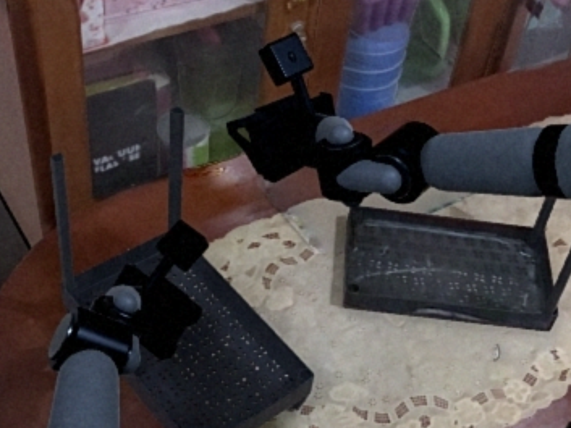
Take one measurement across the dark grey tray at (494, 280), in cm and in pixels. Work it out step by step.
True span ~ 29.1 cm
Edge pixels: (344, 256), (552, 280)
Span in pixels = sqrt((552 - 344)**2 + (280 - 256)**2) = 209 px
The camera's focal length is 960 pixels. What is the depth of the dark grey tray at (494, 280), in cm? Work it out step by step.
Distance from the camera = focal length * true span / span in pixels = 960 * 29.1 / 209 = 133.7 cm
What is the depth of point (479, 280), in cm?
132.3
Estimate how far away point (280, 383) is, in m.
1.111
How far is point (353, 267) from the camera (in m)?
1.304
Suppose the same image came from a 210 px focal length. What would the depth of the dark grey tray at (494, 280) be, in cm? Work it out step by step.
Distance from the camera = focal length * true span / span in pixels = 210 * 29.1 / 209 = 29.2 cm
